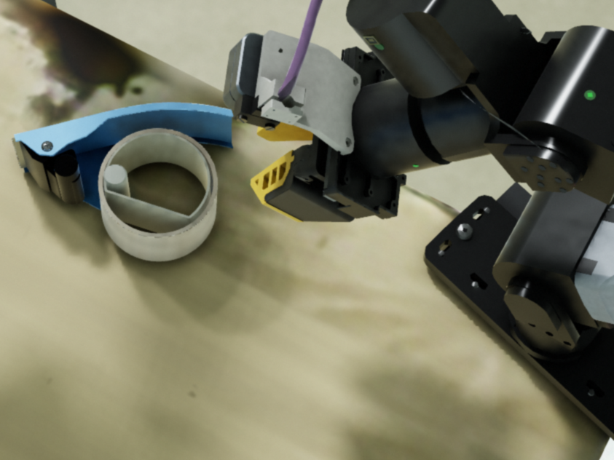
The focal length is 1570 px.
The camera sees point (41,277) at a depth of 1117 millimetres.
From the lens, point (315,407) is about 1091 millimetres away.
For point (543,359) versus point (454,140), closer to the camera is point (454,140).
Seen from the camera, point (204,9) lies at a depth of 2048 millimetres.
